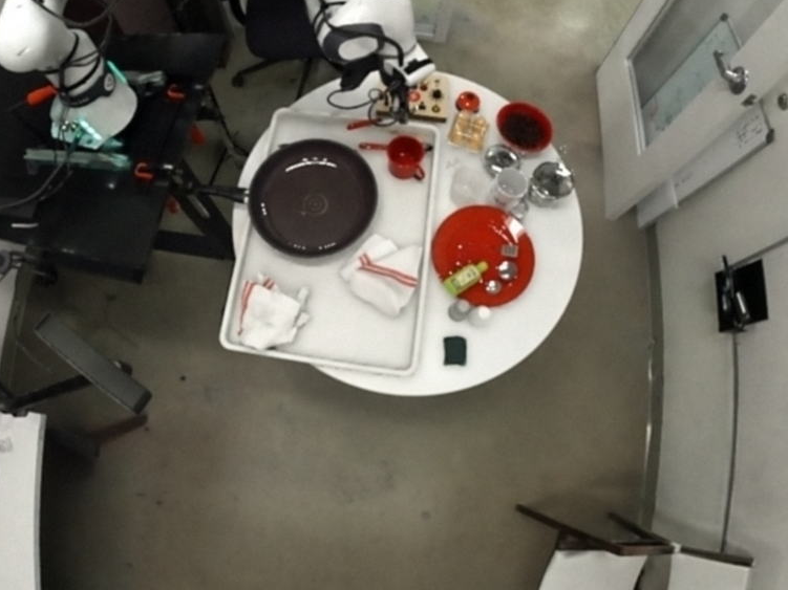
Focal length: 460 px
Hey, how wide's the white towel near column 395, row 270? 6.4 in
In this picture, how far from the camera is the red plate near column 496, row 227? 44.3 in
